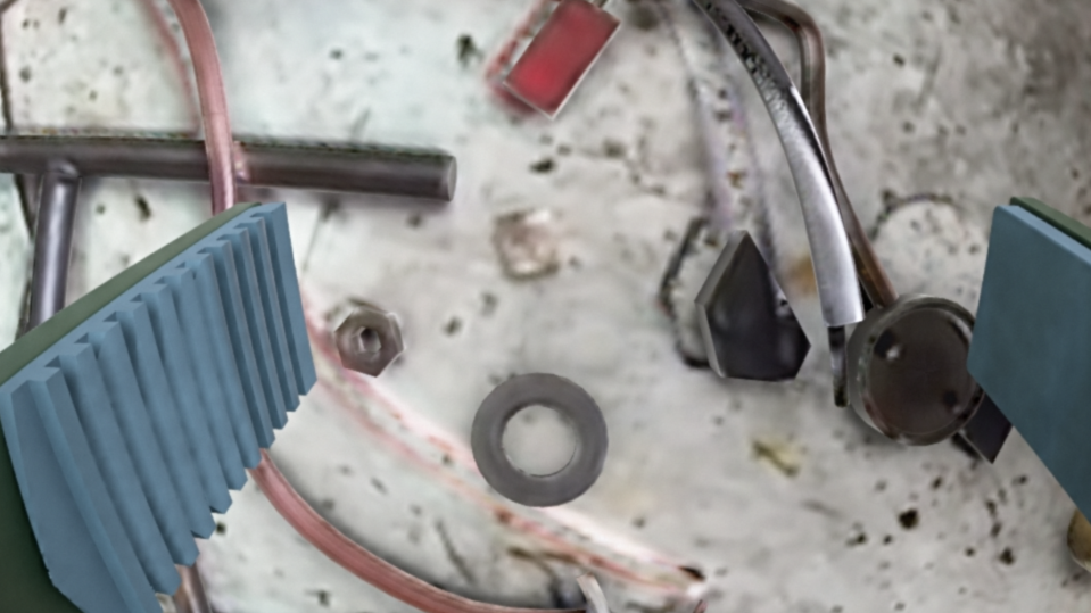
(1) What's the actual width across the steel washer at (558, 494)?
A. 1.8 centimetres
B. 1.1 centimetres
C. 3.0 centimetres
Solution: C. 3.0 centimetres
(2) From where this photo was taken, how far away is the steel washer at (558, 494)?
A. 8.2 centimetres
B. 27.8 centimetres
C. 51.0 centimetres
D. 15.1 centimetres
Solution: D. 15.1 centimetres
